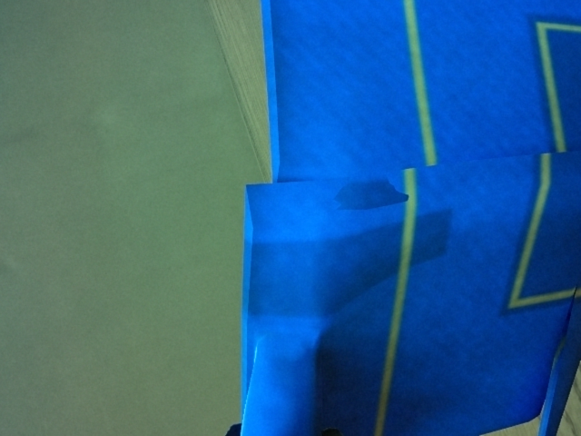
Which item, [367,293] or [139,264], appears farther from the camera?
[139,264]

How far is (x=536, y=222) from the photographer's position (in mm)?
112

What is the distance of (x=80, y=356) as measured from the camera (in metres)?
0.43

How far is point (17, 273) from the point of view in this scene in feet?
1.38

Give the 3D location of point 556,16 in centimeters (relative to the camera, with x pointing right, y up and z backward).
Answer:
(6.0, 4.6, -11.8)

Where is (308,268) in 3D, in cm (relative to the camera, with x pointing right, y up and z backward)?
(0.3, -0.8, -8.6)

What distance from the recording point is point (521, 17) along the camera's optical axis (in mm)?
115

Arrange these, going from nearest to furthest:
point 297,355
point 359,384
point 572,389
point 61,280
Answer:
point 297,355 → point 359,384 → point 572,389 → point 61,280

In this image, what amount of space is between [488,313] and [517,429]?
0.21 meters

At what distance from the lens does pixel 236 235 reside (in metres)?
0.49

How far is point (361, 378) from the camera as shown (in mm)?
103

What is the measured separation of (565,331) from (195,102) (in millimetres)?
427

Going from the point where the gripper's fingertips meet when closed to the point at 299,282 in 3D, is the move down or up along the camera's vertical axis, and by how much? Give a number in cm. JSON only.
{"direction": "up", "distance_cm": 3.1}

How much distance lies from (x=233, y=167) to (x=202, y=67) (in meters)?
0.10

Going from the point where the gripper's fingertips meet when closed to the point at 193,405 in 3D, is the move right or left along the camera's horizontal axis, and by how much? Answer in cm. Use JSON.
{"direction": "left", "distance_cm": 8.4}

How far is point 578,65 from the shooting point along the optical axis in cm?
11.7

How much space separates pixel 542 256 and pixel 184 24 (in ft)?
1.53

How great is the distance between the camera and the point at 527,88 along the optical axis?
11.2cm

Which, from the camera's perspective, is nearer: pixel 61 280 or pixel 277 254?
pixel 277 254

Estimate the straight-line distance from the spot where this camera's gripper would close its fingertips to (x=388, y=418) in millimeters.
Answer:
36

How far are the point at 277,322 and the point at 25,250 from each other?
402mm

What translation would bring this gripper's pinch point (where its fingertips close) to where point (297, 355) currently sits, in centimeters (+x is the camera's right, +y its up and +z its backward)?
(0.2, 2.0, 1.0)

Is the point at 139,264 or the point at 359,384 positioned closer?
the point at 359,384

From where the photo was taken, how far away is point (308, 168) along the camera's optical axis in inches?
3.53

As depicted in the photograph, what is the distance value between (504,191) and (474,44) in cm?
3.2

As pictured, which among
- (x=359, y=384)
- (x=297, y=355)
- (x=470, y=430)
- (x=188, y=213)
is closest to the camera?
(x=297, y=355)

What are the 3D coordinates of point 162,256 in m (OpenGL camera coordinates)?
(-0.114, -0.035, -0.466)
